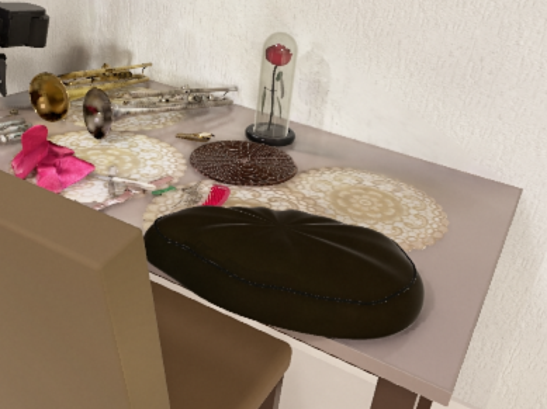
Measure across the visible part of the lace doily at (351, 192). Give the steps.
Physical span ≈ 35.4 cm
Edge pixels: (301, 170), (442, 233)
Span in pixels = √((442 − 301)² + (233 − 170)²) = 154 px
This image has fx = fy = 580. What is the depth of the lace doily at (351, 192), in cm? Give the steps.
Depth = focal length × physical span ÷ span in pixels = 580 × 35.4 ÷ 154 = 133.3 cm
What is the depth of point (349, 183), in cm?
131.0
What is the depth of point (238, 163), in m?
1.321
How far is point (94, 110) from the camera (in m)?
1.382
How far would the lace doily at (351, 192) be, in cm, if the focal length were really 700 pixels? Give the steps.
Depth = focal length × physical span ÷ span in pixels = 700 × 35.4 ÷ 154 = 160.9 cm
